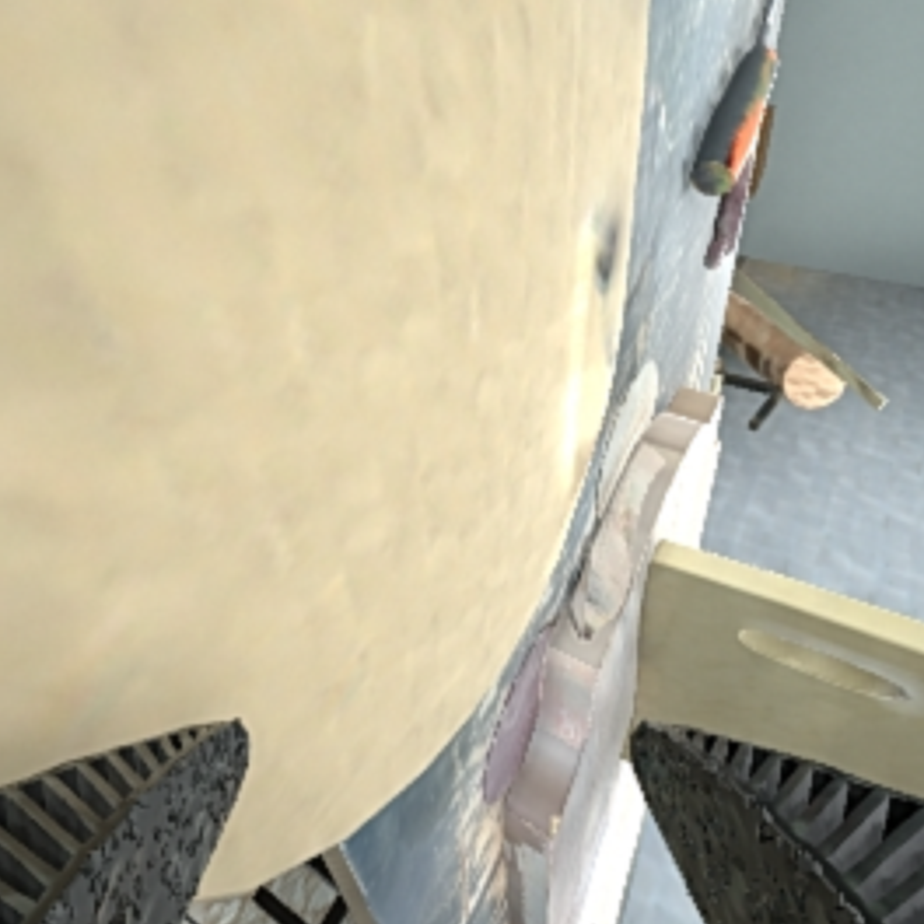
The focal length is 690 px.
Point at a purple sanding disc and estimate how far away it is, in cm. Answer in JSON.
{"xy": [530, 680], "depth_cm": 44.1}
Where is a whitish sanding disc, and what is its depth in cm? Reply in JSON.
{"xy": [614, 453], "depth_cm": 47.5}
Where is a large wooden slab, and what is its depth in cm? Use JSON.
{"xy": [575, 712], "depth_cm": 46.7}
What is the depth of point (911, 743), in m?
0.450
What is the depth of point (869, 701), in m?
0.448
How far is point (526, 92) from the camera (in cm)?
18.2
